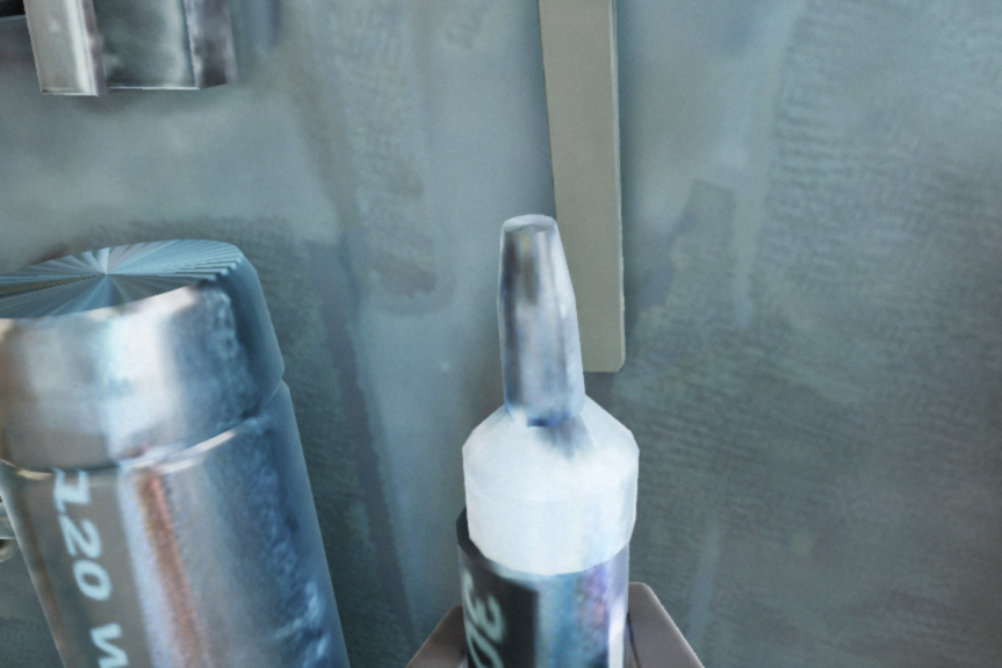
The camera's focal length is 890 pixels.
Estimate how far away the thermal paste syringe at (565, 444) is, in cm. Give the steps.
Physical size ≈ 1.7 cm
Edge pixels: (466, 439), (638, 449)
Size in pixels = √((638 - 466)² + (449 - 439)²) = 172 px
Distance = focal length · physical size / size in pixels = 890 · 1.7 / 172 = 8.8 cm
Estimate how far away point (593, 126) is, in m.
0.125
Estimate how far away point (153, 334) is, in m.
0.118
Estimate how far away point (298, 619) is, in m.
0.143
